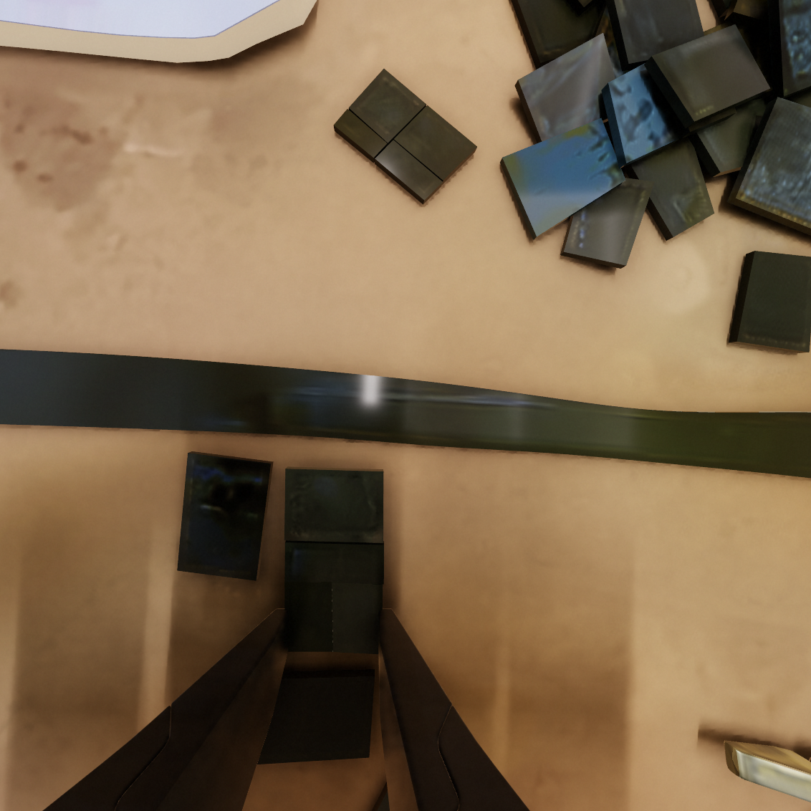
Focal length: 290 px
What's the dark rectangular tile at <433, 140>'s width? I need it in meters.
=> Approximately 0.021 m.
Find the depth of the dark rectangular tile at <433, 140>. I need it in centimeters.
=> Somewhere near 9.2 cm.
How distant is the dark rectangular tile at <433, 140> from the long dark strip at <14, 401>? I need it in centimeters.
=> I'd say 15.5 cm.
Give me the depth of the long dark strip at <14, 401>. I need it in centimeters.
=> Its depth is about 9.0 cm.
